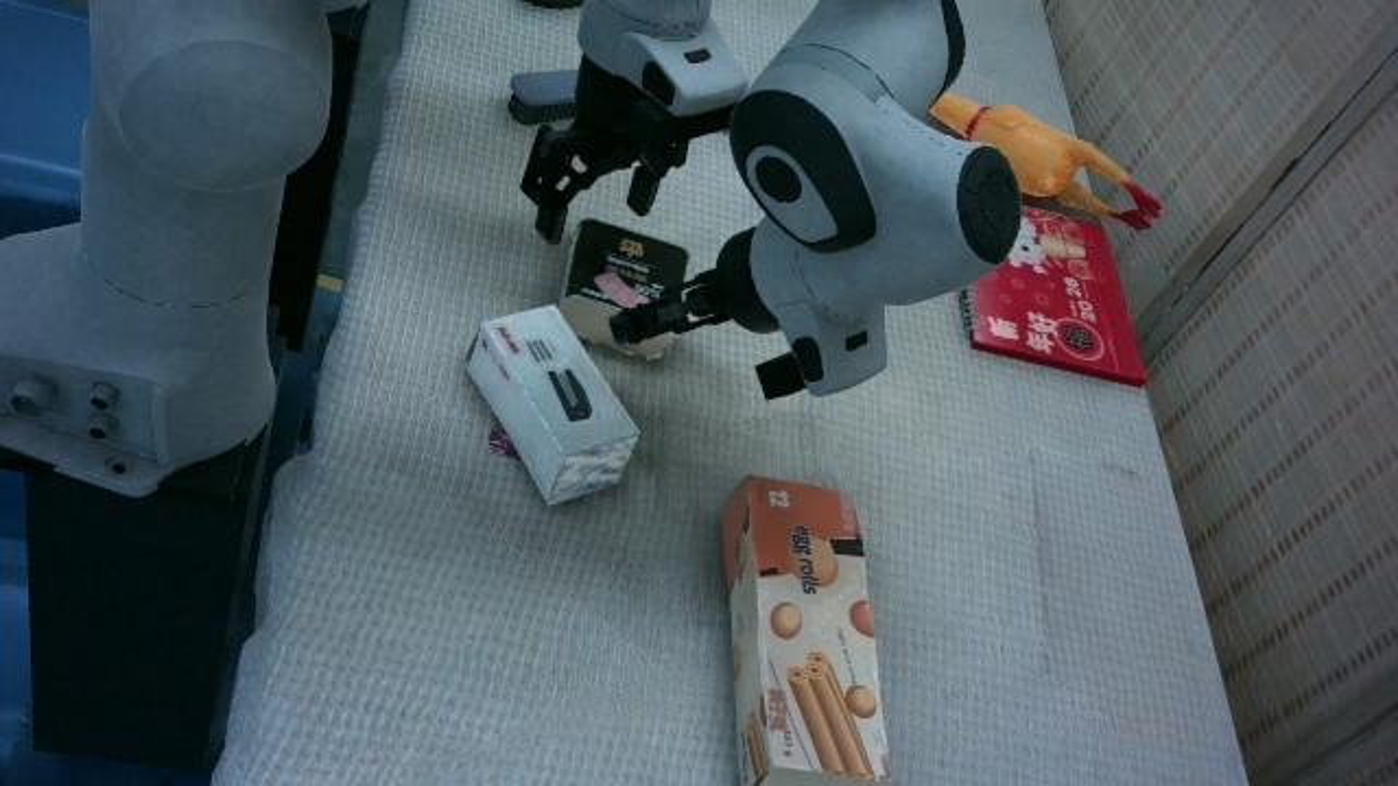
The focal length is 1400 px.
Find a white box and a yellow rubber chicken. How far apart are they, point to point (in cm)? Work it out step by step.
White box: pixel (584, 424), depth ~ 97.9 cm
Yellow rubber chicken: pixel (1032, 156), depth ~ 139.3 cm
Difference in the image plane ~ 48.4 cm
Depth difference = 139.3 - 97.9 = 41.4 cm
Total distance = sqrt(difference in the image plane**2 + depth difference**2) = sqrt(48.4**2 + 41.4**2) = 63.7 cm
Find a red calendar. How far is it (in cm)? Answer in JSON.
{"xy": [1038, 289], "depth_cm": 133.0}
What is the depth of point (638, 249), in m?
1.129
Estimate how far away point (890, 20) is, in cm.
84.3
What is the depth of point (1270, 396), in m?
1.369
